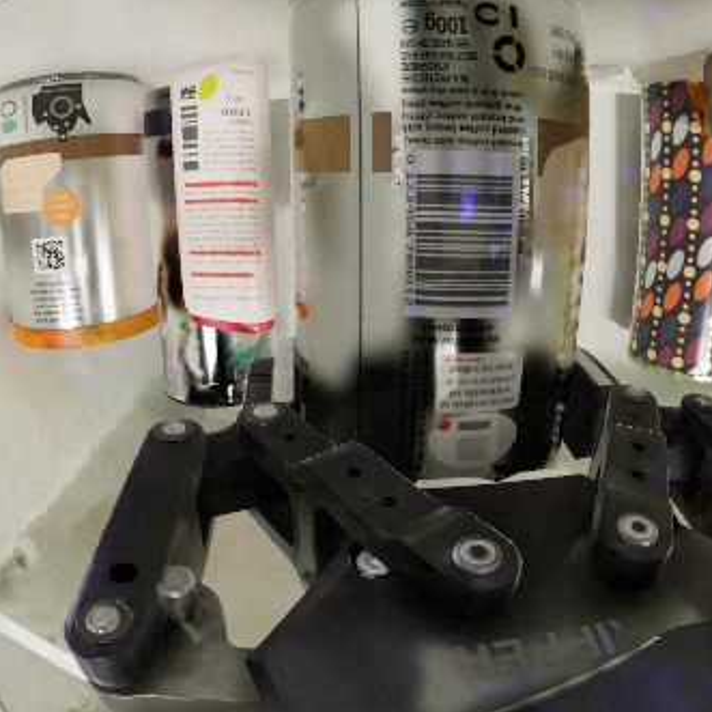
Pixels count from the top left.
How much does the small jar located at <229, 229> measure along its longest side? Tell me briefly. Around 116 mm, longest side.
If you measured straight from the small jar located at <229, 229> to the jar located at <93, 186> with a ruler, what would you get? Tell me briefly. 60 mm or so.
